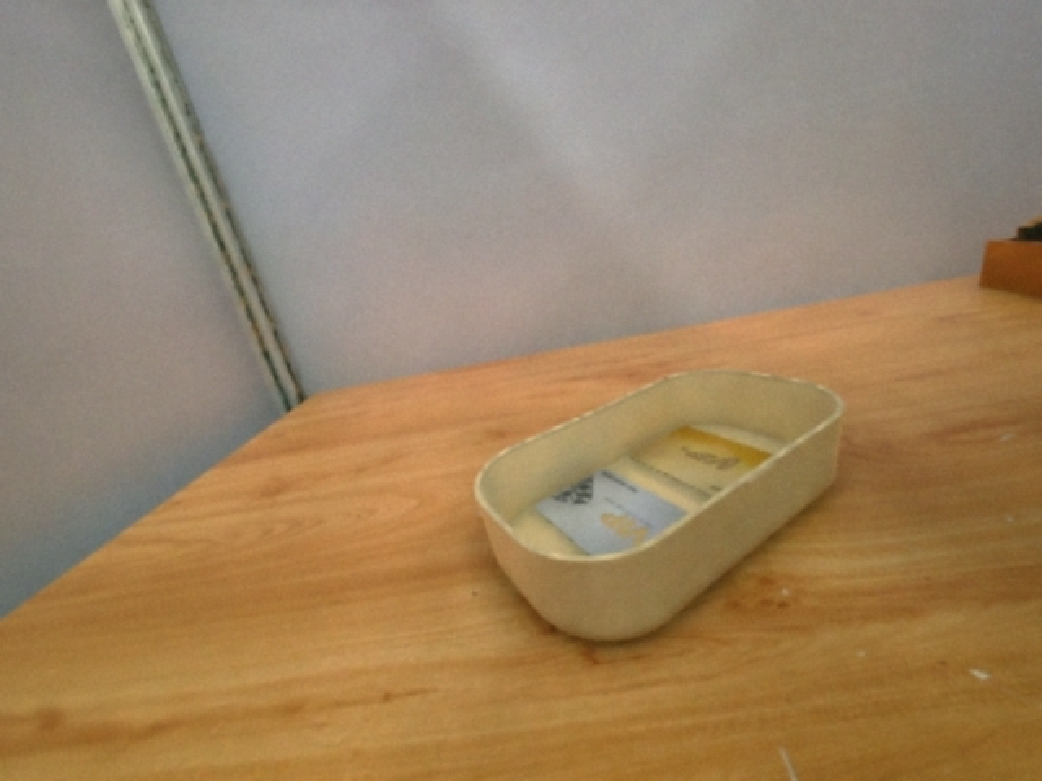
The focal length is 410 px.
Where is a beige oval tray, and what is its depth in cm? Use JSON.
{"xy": [684, 568], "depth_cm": 15.0}
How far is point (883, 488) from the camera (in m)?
0.204
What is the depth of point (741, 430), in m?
0.270
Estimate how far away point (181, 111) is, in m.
0.460
